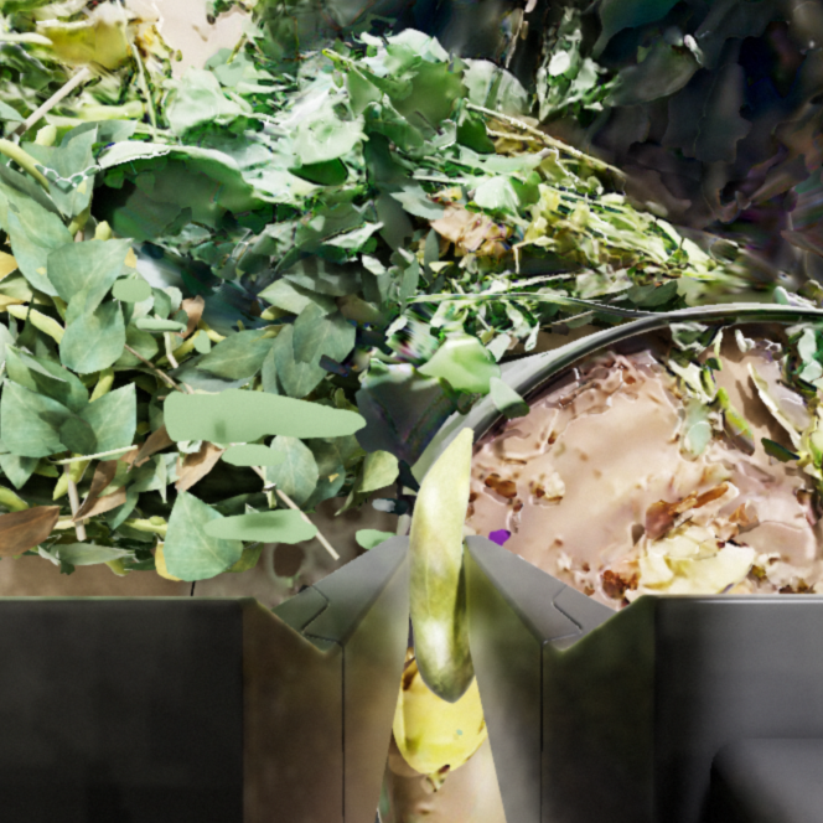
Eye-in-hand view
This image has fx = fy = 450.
what's the forward distance to the leafy foliage at 24,382 from the fingertips along the tool axis
0.168 metres

Operator question: is the leafy foliage at 24,382 to the gripper's left in this view?
Yep

